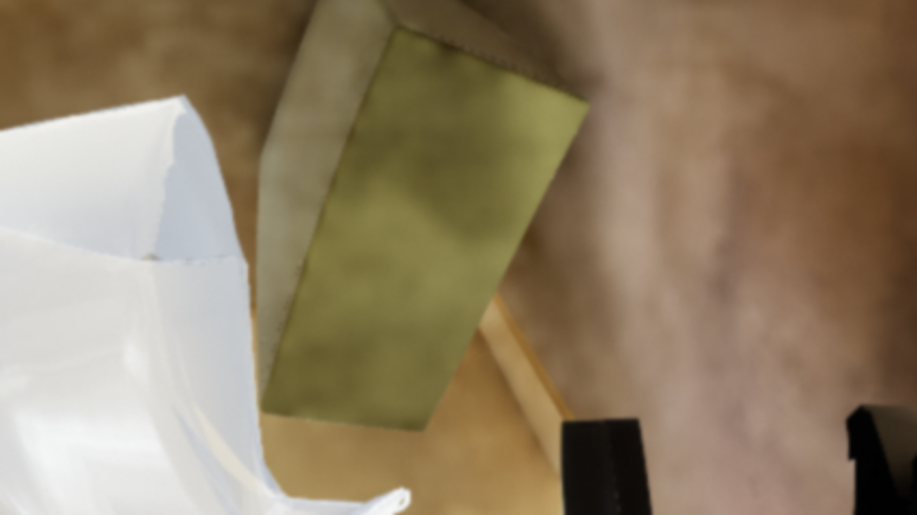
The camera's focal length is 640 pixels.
Question: In which direction and by how much should the end effector translate sideways to align with the small carton near (409, 92)?
Answer: It's 3.0cm left.

Question: How far from the tips of my gripper is the point at (563, 323)?
Answer: It's 6.5cm.

Question: Forward distance along the gripper's axis, fingertips to the small carton near (409, 92)?
Answer: Around 3.2cm to go.

